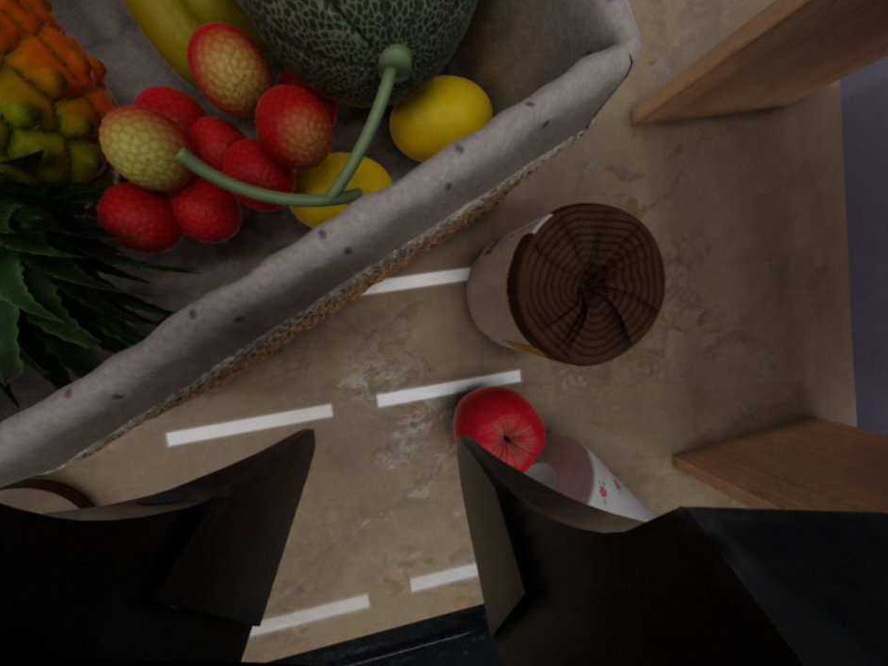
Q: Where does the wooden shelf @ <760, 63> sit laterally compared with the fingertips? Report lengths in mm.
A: right: 297 millimeters
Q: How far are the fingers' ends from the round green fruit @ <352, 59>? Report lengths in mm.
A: 165 millimeters
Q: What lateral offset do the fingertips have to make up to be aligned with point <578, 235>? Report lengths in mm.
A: right: 122 millimeters
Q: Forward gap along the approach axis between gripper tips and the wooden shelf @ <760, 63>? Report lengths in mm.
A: 246 millimeters
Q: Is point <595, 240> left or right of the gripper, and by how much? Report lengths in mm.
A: right: 135 millimeters
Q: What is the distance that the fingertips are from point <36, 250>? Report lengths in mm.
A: 152 millimeters
